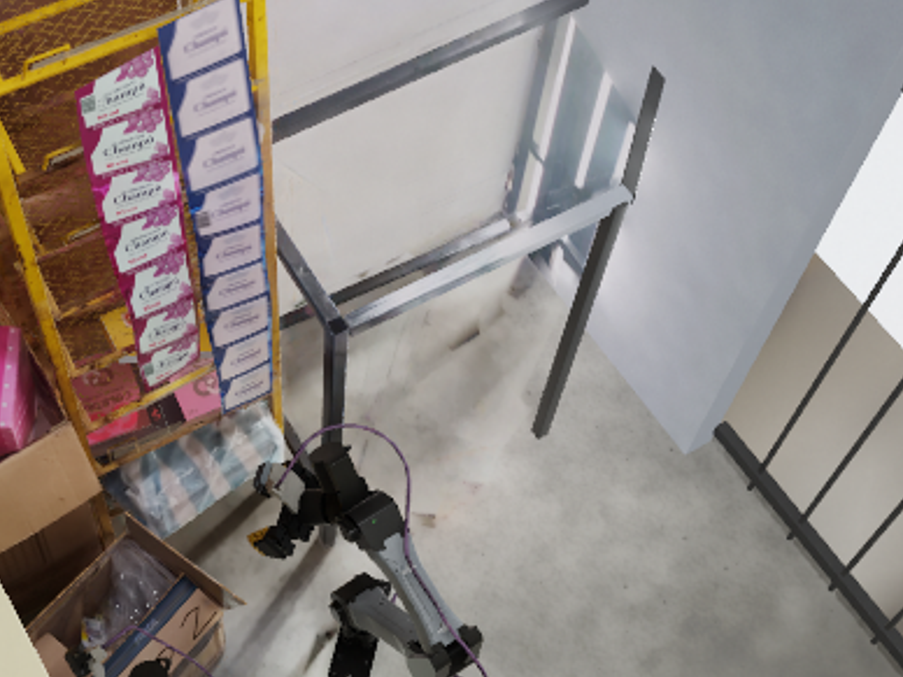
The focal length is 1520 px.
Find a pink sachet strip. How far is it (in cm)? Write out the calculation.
Pixel: (147, 226)
Edges: (100, 227), (183, 214)
Span in the image = √((183 - 100)² + (227 - 214)²) = 84 px
Physical span ≈ 10.7 cm
Distance = focal length · physical span / span in the image = 1520 · 10.7 / 84 = 193.6 cm
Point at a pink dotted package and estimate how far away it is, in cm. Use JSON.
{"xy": [10, 431], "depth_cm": 210.3}
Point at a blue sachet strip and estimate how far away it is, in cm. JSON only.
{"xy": [194, 75], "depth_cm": 169.6}
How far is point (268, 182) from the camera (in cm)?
199.4
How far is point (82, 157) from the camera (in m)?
1.764
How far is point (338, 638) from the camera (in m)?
2.610
